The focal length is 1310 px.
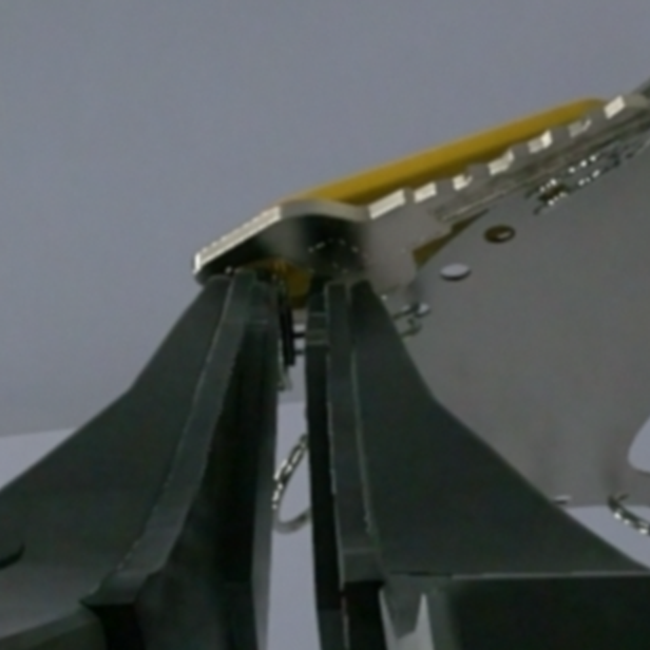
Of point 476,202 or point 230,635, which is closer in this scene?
point 230,635

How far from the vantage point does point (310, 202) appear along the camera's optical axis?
138mm

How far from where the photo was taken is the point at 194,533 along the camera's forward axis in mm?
89

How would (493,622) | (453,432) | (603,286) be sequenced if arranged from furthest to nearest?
(603,286)
(453,432)
(493,622)

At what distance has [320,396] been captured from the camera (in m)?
0.12

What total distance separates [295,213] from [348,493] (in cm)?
5.1

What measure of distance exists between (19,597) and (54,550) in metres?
0.01

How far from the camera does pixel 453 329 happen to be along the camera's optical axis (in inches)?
6.83

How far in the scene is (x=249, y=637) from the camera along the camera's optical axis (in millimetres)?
119

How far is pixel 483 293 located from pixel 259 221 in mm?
39

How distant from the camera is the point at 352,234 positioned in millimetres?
143

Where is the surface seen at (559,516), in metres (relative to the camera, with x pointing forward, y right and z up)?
(0.085, 0.015, -0.012)

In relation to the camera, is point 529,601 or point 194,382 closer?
point 529,601

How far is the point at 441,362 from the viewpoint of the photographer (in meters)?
0.18

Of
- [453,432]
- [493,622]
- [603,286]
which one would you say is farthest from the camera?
[603,286]

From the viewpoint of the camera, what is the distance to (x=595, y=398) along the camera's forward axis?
194mm

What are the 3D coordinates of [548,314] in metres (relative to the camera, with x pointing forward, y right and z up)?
(0.171, 0.029, 0.001)

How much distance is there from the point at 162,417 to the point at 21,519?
2.0cm

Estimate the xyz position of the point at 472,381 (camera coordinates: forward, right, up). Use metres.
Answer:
(0.187, 0.021, -0.008)

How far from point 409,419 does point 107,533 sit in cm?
3.0

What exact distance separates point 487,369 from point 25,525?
0.11m

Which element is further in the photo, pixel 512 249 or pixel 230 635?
pixel 512 249

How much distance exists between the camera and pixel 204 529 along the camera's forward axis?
94 millimetres
